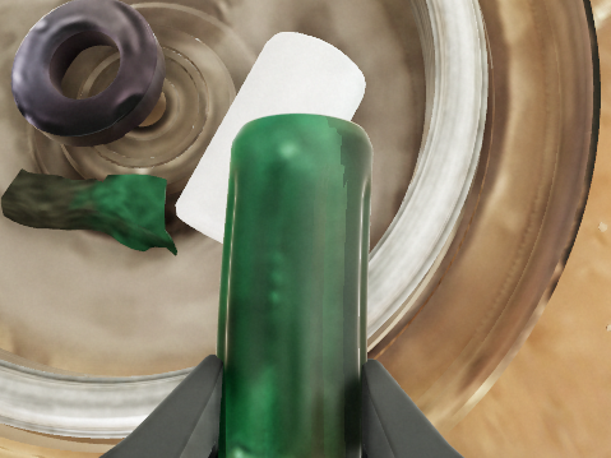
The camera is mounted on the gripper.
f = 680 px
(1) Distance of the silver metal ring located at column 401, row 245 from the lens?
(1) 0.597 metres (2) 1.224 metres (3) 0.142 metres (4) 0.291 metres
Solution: (3)
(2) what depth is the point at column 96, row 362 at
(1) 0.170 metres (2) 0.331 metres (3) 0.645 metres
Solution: (1)
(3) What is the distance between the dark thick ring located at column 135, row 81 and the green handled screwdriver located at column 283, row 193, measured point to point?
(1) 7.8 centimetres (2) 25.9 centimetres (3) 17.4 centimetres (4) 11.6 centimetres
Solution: (1)
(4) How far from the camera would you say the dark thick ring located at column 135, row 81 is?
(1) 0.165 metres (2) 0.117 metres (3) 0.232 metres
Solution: (1)
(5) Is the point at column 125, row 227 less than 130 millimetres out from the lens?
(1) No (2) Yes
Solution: (1)
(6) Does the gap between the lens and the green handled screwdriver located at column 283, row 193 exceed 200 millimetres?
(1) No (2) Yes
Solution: (1)
